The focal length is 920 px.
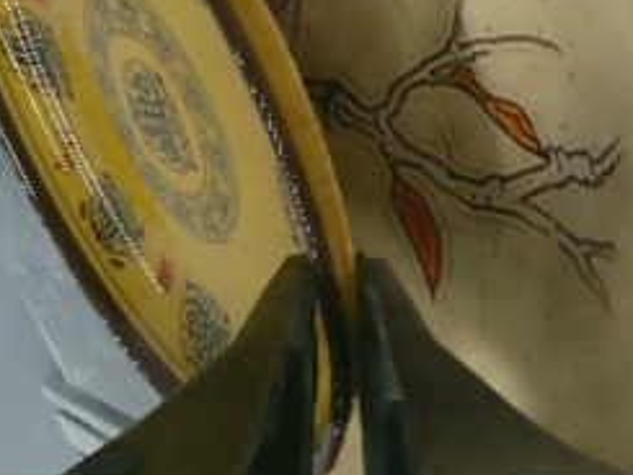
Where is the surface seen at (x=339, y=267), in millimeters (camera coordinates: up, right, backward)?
(-4, 3, -122)

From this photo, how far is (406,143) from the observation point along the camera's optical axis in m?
0.142

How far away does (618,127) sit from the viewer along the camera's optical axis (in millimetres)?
98

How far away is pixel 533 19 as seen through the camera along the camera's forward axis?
0.350ft

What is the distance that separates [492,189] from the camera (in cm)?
13.1

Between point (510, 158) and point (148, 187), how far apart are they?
0.105 m

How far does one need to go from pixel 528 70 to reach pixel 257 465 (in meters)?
0.060

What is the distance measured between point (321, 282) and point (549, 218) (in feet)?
0.103

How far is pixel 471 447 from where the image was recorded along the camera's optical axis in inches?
3.10

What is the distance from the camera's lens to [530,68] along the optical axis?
112 millimetres

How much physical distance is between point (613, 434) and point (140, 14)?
10.7cm

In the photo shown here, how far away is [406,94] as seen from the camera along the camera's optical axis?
0.137m

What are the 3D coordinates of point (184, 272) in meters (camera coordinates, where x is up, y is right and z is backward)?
(-0.008, -0.030, -0.214)

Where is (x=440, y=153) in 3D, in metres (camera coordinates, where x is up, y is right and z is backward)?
(0.013, 0.019, -0.137)

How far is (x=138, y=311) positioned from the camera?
0.232 meters

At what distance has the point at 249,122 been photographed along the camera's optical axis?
15.0 cm
